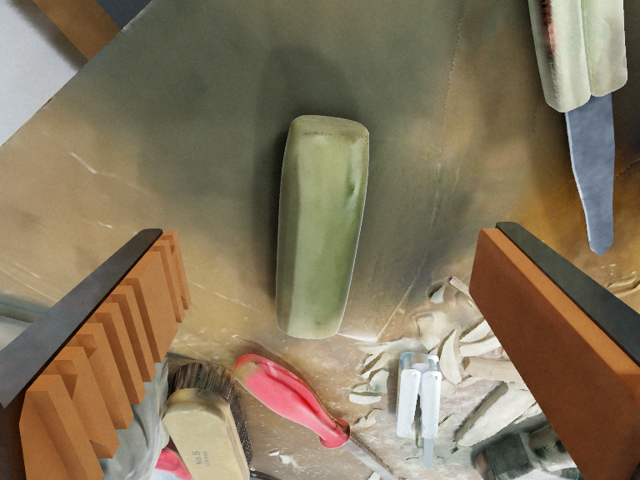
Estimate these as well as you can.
How far into the scene is the red handled file near column 287, row 388, counting from the camera?
(A) 16 inches
(B) 6 inches
(C) 26 inches
(D) 10 inches
D
Depth to pixel column 167, row 437, please.
(A) 24 inches
(B) 5 inches
(C) 11 inches
C
Where along the depth axis is the wooden brush near column 204, row 429, counting from the camera?
(A) 14 inches
(B) 10 inches
B
